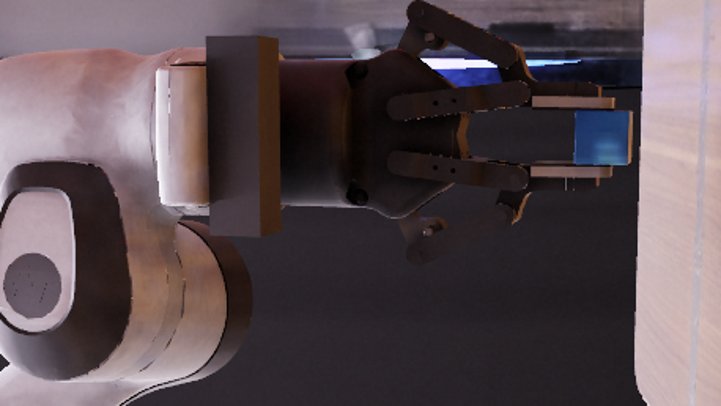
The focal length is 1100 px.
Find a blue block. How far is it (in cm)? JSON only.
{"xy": [606, 134], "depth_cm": 52.0}
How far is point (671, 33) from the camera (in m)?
0.86
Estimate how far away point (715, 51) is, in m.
0.73
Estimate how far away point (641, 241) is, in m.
0.98
